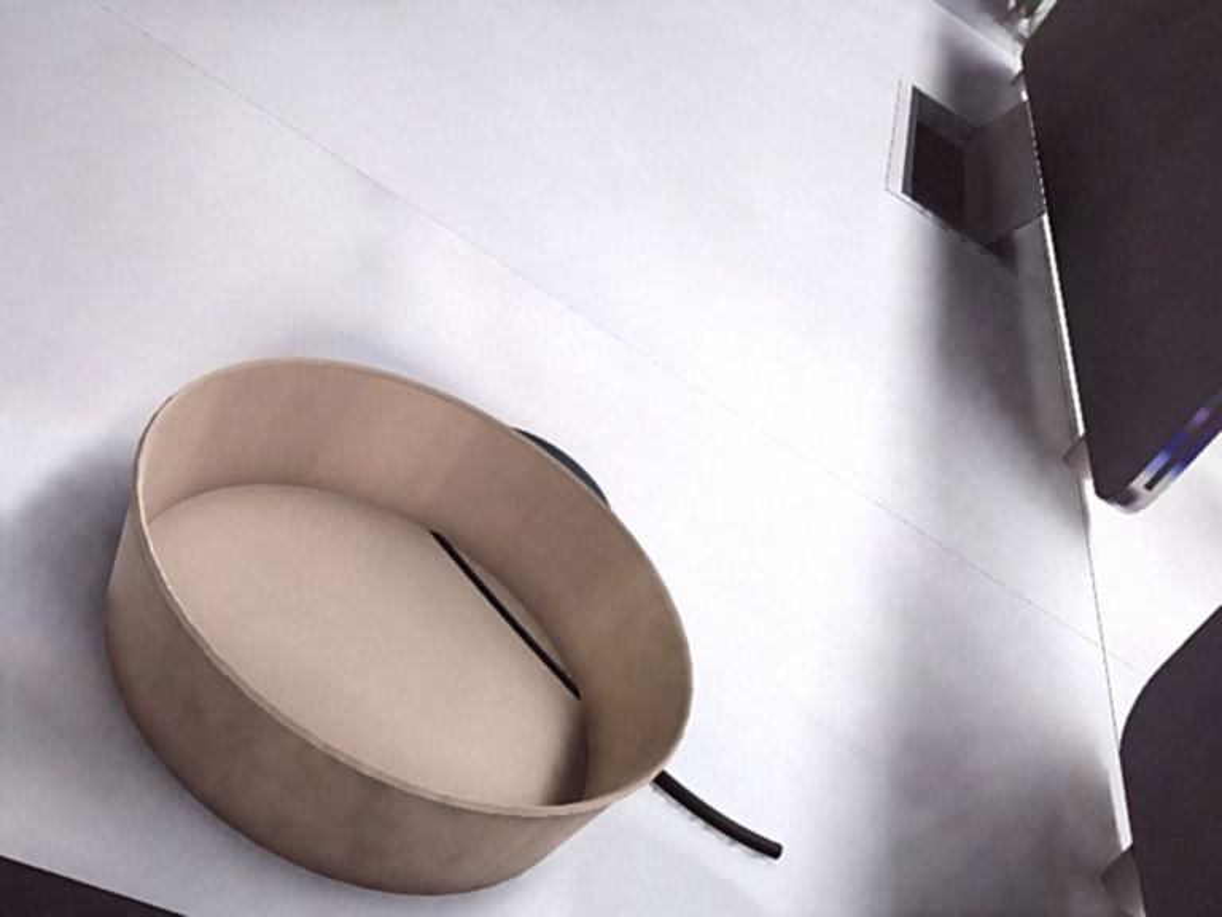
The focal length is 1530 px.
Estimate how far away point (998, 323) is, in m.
1.109
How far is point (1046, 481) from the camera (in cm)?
92.4
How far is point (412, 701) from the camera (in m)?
0.482
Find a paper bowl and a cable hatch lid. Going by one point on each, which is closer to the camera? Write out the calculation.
Paper bowl: pixel (239, 572), depth ≈ 48.4 cm
Cable hatch lid: pixel (1003, 206), depth ≈ 129.3 cm
Compare the depths: 48.4 < 129.3
Answer: paper bowl
